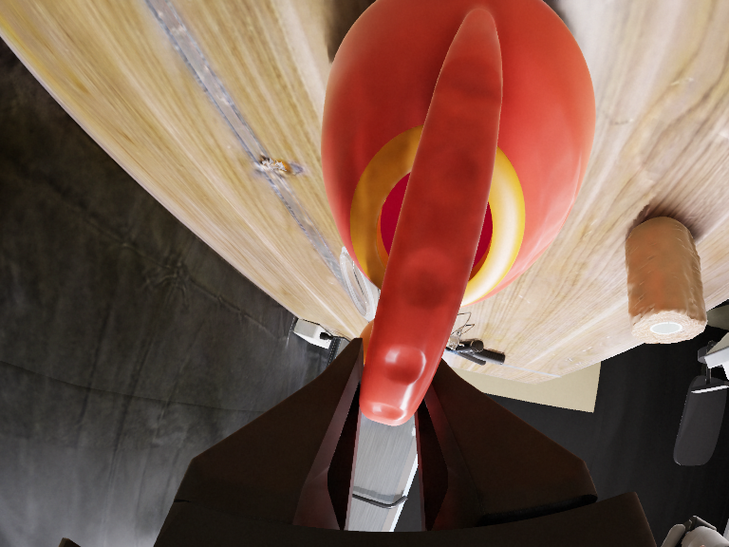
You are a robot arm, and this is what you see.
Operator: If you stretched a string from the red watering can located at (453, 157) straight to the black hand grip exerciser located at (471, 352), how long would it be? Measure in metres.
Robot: About 0.61 m.
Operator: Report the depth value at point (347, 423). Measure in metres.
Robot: About 0.09 m.
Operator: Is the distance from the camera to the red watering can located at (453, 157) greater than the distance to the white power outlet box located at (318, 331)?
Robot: No.
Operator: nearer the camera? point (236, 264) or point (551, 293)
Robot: Point (551, 293).
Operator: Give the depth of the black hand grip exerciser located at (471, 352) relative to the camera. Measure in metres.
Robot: About 0.60 m.
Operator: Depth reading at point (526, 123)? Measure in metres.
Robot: About 0.08 m.
